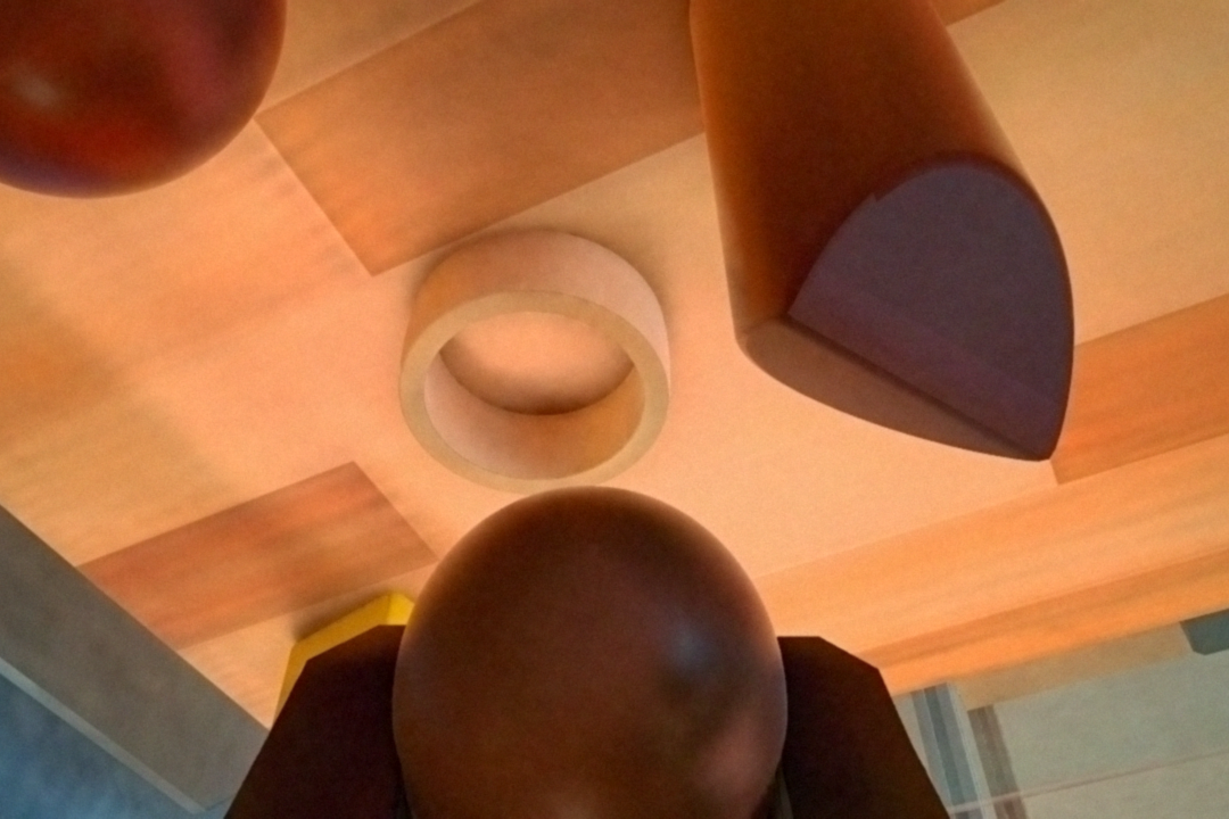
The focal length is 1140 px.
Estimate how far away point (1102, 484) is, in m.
0.20
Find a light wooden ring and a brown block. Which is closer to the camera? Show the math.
Light wooden ring: pixel (601, 283), depth ≈ 15.9 cm
Brown block: pixel (860, 125), depth ≈ 9.2 cm
Compare the depths: 9.2 < 15.9
Answer: brown block
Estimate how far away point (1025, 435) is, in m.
0.09
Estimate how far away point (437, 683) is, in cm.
9.9
